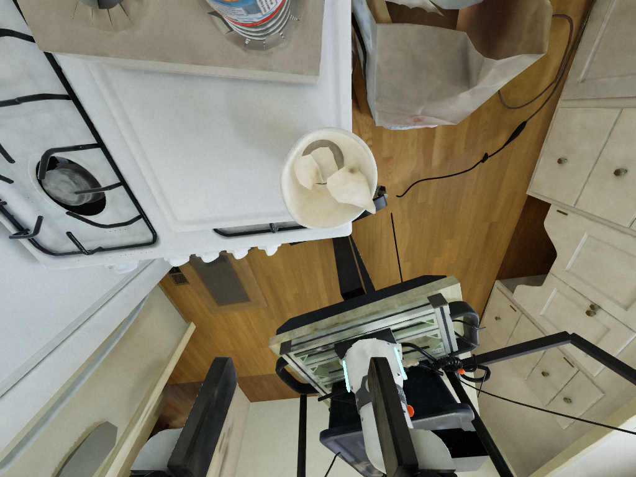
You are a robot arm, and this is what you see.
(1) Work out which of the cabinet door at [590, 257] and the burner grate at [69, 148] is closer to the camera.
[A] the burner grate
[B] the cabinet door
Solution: [A] the burner grate
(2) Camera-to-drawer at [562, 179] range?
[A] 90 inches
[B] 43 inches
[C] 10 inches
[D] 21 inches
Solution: [B] 43 inches
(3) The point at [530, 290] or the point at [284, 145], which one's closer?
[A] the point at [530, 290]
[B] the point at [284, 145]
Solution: [B] the point at [284, 145]
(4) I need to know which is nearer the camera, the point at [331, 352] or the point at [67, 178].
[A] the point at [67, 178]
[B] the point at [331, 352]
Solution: [A] the point at [67, 178]
